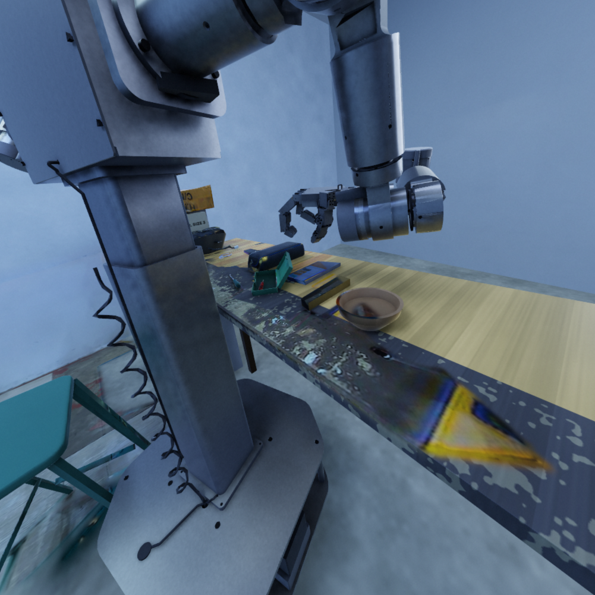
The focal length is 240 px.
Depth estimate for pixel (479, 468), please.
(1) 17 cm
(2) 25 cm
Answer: (2) 25 cm
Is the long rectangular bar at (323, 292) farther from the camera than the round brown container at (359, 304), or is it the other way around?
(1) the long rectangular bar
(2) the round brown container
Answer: (1) the long rectangular bar
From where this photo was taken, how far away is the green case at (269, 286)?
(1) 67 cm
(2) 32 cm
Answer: (1) 67 cm
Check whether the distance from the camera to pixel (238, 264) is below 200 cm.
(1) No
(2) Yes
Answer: (2) Yes
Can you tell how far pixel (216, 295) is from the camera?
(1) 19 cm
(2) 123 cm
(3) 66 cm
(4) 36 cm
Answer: (3) 66 cm
